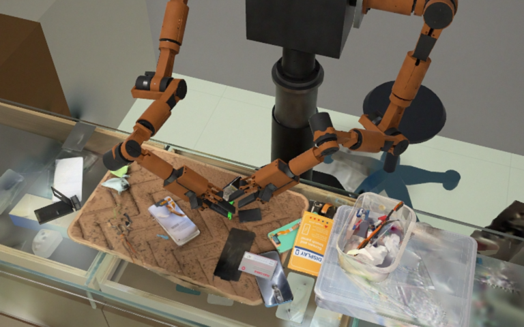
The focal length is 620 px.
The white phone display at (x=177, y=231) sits 1.77 m from the camera.
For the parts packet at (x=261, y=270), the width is 0.06 m.
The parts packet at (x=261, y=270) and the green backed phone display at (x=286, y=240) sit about 0.12 m from each other.
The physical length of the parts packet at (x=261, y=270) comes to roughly 0.09 m.
